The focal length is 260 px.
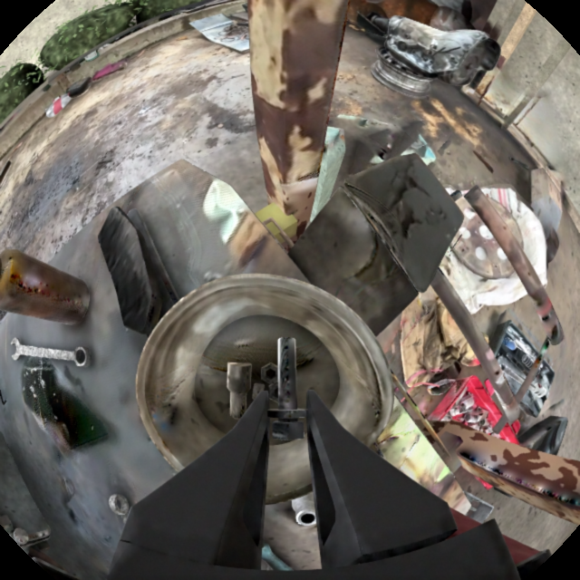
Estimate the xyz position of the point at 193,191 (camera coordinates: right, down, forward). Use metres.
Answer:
(-0.096, -0.098, 0.232)

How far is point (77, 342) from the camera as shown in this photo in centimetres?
18.9

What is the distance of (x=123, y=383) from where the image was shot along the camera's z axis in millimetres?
183

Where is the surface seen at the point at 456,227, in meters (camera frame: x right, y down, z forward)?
(0.163, -0.062, 0.210)

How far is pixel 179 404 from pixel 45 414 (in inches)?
8.73

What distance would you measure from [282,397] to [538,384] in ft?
3.826

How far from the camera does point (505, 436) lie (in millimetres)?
590

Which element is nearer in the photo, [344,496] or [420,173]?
[344,496]

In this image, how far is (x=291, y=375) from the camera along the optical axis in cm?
9.9

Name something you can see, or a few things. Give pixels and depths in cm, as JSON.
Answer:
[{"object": "dark grey plate", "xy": [361, 282], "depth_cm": 19.3}, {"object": "silver wrench", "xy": [43, 352], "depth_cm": 17.6}, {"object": "brown oil bottle", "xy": [50, 294], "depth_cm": 14.4}, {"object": "stepped metal cylinder", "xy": [243, 372], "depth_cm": 13.5}, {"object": "crumpled beige material", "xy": [439, 354], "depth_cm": 64.4}]

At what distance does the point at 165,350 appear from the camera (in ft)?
0.367

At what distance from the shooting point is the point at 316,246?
207 millimetres

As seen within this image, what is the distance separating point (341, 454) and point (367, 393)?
6.7cm

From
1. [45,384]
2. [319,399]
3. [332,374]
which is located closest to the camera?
[319,399]

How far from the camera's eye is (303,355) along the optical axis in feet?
0.495

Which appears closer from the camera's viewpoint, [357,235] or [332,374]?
[332,374]

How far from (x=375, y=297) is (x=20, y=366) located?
39.9 cm

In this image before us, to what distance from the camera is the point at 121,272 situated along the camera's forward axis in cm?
17.5
